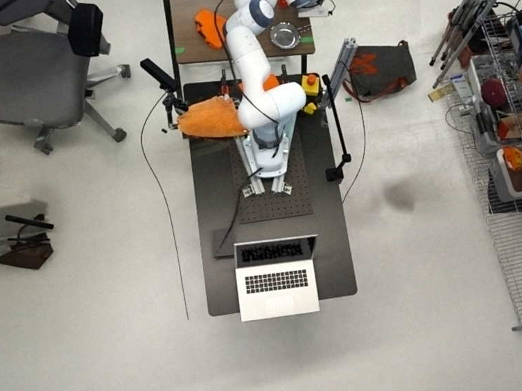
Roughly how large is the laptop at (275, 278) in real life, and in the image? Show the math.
Actual size: about 30.7 cm
Opposite edges: (237, 283), (314, 274)
Size in the image = sqrt((314 - 237)^2 + (283 - 274)^2) = 78 px
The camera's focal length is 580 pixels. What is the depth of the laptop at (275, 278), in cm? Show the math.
Distance from the camera = focal length * actual size / size in the image = 580 * 30.7 / 78 = 228.3 cm
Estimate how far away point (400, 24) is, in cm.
360.8
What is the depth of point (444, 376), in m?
3.006
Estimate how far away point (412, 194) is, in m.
3.284
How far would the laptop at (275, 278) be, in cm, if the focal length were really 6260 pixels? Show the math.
Distance from the camera = focal length * actual size / size in the image = 6260 * 30.7 / 78 = 2463.9 cm
